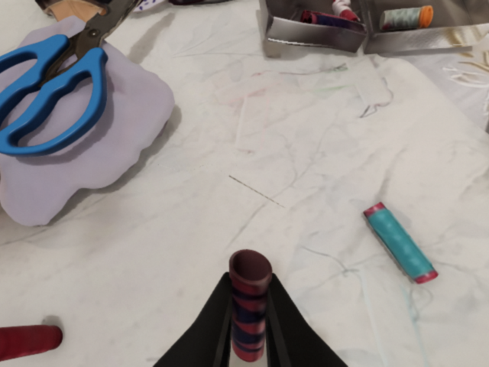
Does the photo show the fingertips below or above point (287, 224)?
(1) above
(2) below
(2) below
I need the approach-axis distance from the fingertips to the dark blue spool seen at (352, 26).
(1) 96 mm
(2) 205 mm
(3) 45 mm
(2) 205 mm
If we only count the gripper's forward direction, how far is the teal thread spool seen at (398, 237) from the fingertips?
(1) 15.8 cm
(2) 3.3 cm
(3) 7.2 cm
(3) 7.2 cm
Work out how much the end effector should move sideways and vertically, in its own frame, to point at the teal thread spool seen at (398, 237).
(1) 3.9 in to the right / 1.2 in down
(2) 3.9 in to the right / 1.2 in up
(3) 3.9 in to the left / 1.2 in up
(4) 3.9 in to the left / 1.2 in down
(1) 3.9 in to the right / 1.2 in down
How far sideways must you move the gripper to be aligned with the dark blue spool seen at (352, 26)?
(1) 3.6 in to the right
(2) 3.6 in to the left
(1) 3.6 in to the right
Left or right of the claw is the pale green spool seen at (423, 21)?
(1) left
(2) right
(2) right
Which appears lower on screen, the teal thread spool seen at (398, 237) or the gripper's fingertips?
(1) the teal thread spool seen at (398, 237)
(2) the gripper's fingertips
(2) the gripper's fingertips
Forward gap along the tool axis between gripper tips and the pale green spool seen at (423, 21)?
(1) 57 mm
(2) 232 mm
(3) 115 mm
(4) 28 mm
(2) 232 mm
